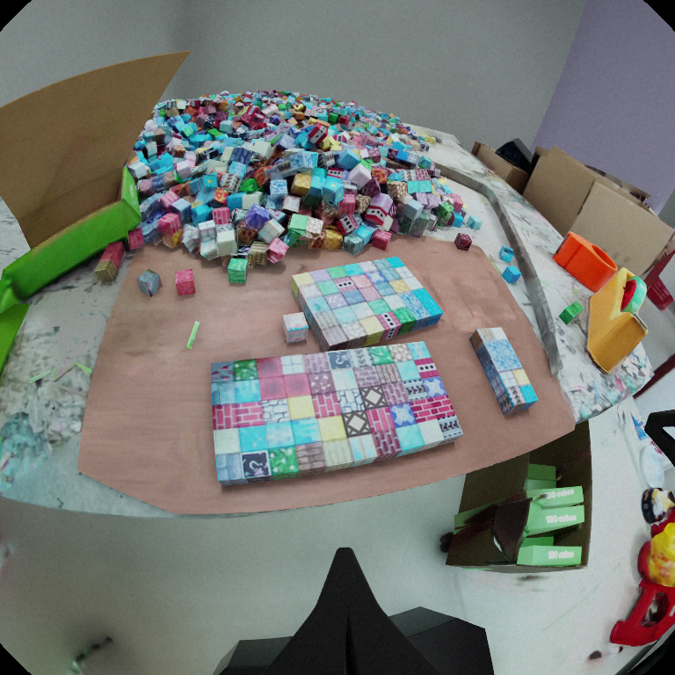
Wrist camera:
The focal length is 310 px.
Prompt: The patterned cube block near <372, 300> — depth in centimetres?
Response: 33.0 centimeters

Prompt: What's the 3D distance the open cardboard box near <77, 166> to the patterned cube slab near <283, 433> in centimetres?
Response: 36.6 centimeters

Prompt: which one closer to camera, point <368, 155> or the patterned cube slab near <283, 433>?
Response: the patterned cube slab near <283, 433>

